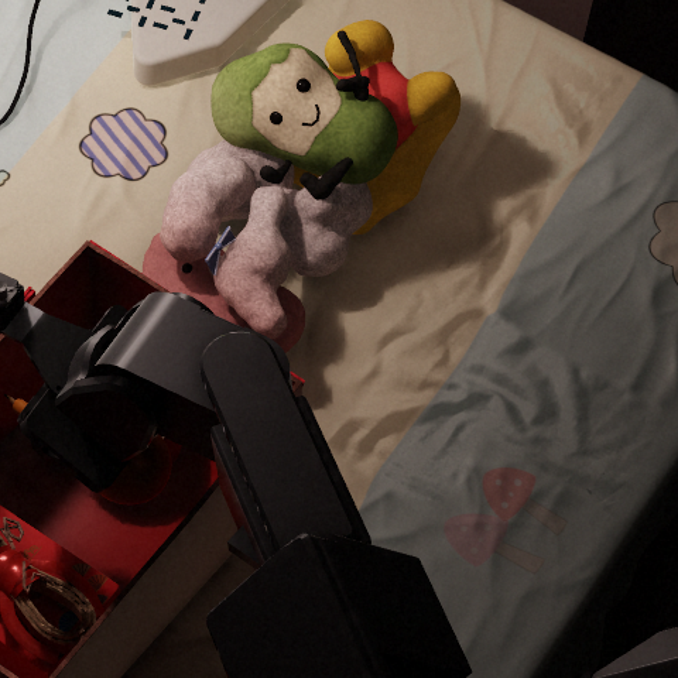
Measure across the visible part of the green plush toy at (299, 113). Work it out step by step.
Actual size ≈ 10.8 cm
Opposite edges: (263, 49), (338, 184)
Apparent size = √((338 − 263)² + (184 − 49)²) = 154 px
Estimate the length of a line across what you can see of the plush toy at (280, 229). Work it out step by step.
Actual size ≈ 13.1 cm
Opposite edges: (197, 156), (329, 273)
Apparent size = √((329 − 197)² + (273 − 156)²) = 176 px
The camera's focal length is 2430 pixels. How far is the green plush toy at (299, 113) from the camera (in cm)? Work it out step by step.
Distance from the camera = focal length × actual size ÷ apparent size = 2430 × 10.8 ÷ 154 = 170.4 cm
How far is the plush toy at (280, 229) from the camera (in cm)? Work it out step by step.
Distance from the camera = focal length × actual size ÷ apparent size = 2430 × 13.1 ÷ 176 = 180.9 cm
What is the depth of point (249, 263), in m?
1.653
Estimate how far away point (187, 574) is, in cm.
156.7
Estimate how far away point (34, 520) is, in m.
1.637
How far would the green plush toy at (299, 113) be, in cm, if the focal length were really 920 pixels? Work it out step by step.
Distance from the camera = focal length × actual size ÷ apparent size = 920 × 10.8 ÷ 154 = 64.5 cm
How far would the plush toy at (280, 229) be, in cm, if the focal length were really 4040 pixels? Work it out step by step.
Distance from the camera = focal length × actual size ÷ apparent size = 4040 × 13.1 ÷ 176 = 300.7 cm
